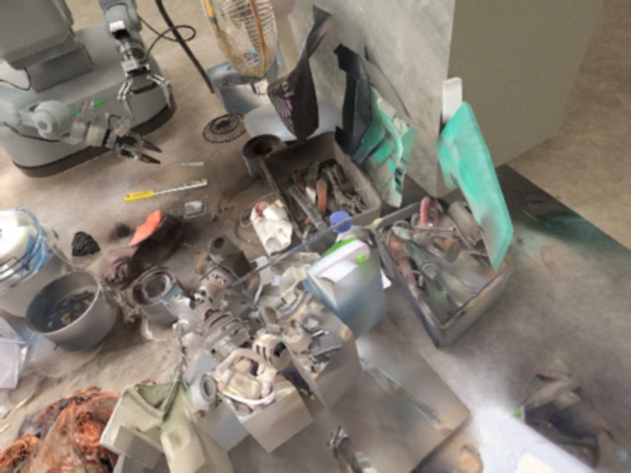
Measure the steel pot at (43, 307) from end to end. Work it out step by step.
True size ≈ 19.2 cm
Edges: (45, 285), (99, 339)
Apparent size = √((99 - 45)² + (339 - 285)²) = 76 px
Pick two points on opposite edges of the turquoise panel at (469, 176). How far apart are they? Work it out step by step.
True size ≈ 37.0 cm
Edges: (442, 90), (499, 267)
Apparent size = √((499 - 442)² + (267 - 90)²) = 186 px
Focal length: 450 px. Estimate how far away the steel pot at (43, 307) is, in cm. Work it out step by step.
Distance = focal length · true size / apparent size = 450 · 19.2 / 76 = 113.7 cm
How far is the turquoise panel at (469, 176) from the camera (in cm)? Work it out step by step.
Distance = focal length · true size / apparent size = 450 · 37.0 / 186 = 89.5 cm
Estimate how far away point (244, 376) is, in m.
0.770
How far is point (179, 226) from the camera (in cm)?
129.0
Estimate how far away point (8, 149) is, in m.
1.444
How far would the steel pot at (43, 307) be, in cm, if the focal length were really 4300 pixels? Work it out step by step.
Distance = focal length · true size / apparent size = 4300 · 19.2 / 76 = 1086.3 cm
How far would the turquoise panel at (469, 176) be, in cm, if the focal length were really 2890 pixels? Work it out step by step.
Distance = focal length · true size / apparent size = 2890 · 37.0 / 186 = 574.9 cm
